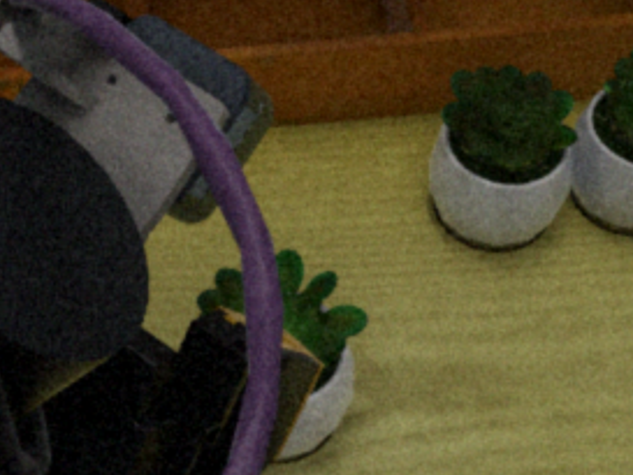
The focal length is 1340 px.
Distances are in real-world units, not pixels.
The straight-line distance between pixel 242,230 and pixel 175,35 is 11.3 centimeters.
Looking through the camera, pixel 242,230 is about 24.6 centimeters away.
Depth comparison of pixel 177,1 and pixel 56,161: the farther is pixel 177,1.
